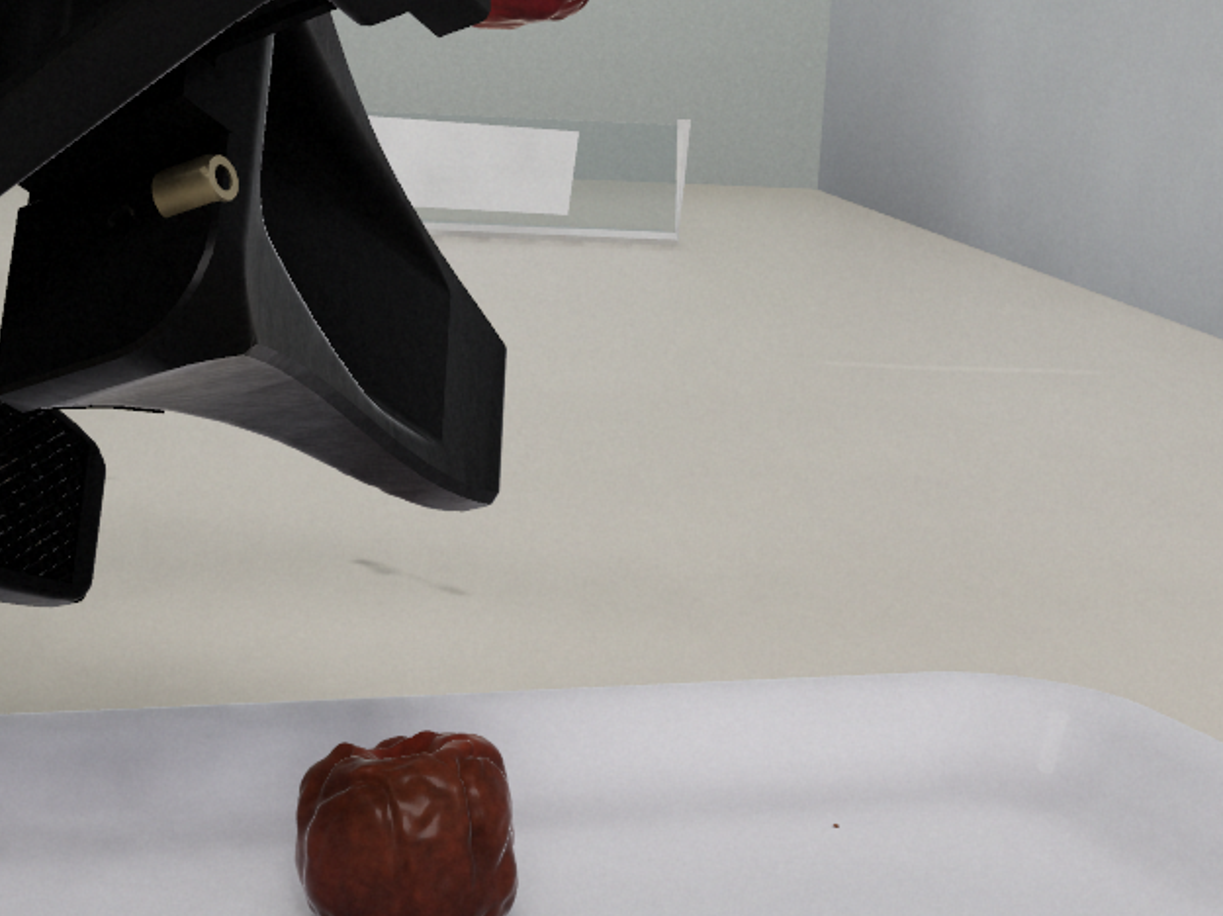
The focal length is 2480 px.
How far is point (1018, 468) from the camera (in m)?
0.693
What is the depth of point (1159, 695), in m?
0.453
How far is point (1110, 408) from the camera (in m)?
0.822
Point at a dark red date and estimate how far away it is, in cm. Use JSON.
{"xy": [437, 866], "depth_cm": 29.6}
